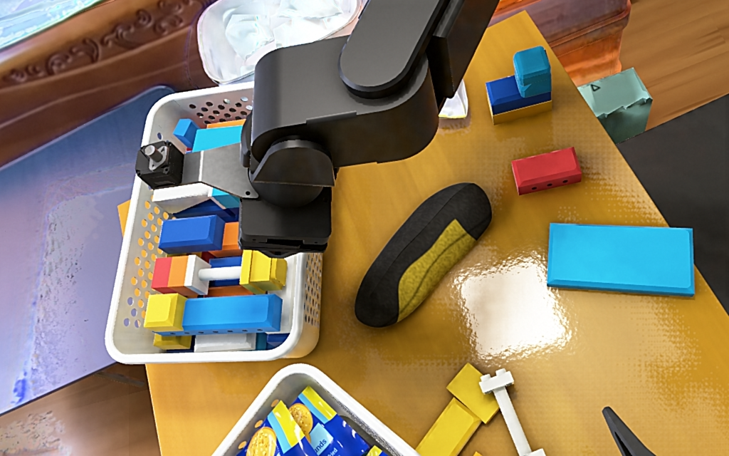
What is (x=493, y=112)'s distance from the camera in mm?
676

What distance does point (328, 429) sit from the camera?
1.723 ft

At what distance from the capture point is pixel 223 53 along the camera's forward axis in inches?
40.26

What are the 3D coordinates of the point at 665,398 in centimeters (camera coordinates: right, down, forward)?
(26.8, 15.2, 54.5)

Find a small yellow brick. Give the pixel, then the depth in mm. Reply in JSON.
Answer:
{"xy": [170, 308], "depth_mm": 590}

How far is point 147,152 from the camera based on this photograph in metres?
0.415

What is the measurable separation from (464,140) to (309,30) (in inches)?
16.01

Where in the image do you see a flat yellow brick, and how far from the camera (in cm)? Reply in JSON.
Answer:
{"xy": [471, 399], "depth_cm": 58.0}

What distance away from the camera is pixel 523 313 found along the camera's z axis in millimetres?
608

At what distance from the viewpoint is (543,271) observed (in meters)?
0.619

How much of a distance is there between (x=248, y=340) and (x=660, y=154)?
0.651 m

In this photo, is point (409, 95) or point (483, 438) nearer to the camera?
point (409, 95)

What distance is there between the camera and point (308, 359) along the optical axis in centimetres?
65.3

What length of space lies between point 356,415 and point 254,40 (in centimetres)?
67.0

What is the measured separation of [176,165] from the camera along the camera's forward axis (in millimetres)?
435

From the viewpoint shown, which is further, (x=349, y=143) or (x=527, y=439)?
(x=527, y=439)

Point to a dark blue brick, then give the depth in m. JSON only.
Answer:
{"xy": [175, 242], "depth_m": 0.643}

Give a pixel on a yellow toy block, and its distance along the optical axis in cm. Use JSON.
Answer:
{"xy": [166, 343], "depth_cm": 62.9}

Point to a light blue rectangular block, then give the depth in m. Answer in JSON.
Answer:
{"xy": [668, 261], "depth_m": 0.575}

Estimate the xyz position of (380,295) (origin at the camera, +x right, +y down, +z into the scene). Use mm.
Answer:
(16, 69, 626)

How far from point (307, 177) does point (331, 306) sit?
0.306 metres

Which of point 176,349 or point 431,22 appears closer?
point 431,22
